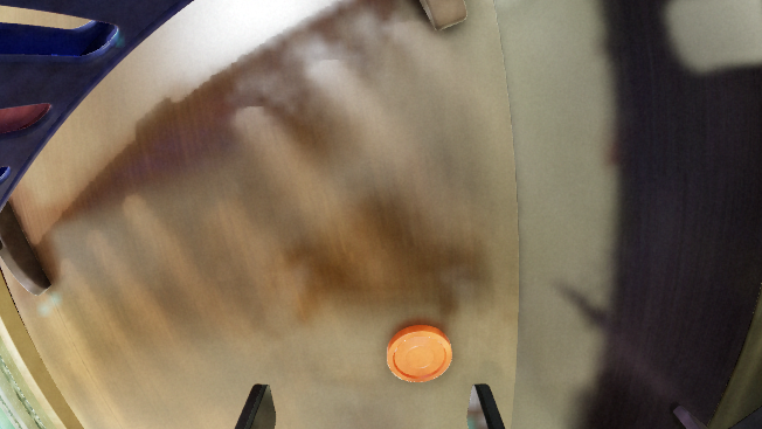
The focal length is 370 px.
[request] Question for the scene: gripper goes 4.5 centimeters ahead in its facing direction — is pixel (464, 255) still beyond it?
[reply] no
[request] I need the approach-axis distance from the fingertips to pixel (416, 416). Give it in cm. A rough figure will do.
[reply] Roughly 3 centimeters ahead of the tips.
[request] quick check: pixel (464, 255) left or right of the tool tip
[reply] Pixel (464, 255)? right.
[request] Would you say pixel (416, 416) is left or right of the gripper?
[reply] The answer is right.
